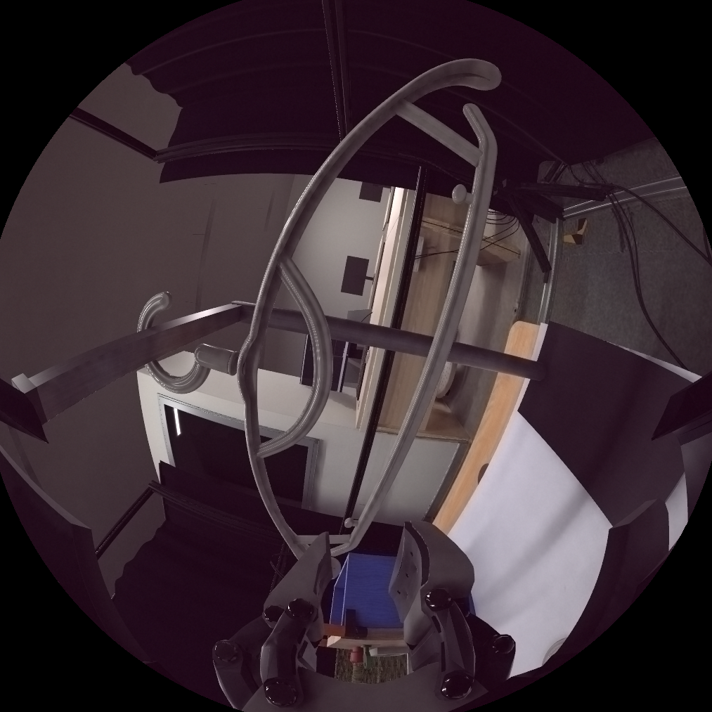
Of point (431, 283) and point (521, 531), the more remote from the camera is point (431, 283).
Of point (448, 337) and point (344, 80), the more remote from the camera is point (344, 80).
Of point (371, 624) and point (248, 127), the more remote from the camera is point (248, 127).
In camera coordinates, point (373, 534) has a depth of 141.3 cm.
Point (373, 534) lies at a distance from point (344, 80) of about 217.7 cm.
